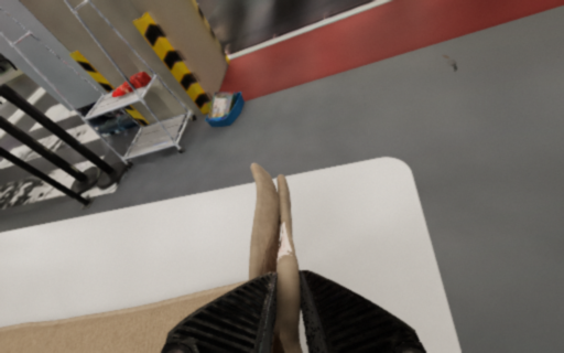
<question>depth of the surface at (219, 246)
Use inches.</question>
<answer>17.3</answer>
<question>Order the surface at (458, 252) and the surface at (408, 235) by distance to the camera: which is closest?</question>
<answer>surface at (408, 235)</answer>
<question>Please tell me whether the surface at (561, 95) or the surface at (141, 293) is farther from the camera.</question>
<answer>surface at (561, 95)</answer>
<question>Which lies at a shorter distance from the camera: the surface at (367, 267) or the surface at (465, 282)?</question>
<answer>surface at (367, 267)</answer>
<question>what's the real distance the surface at (408, 235) to the surface at (219, 246)
Use inches.</question>
<answer>10.7</answer>
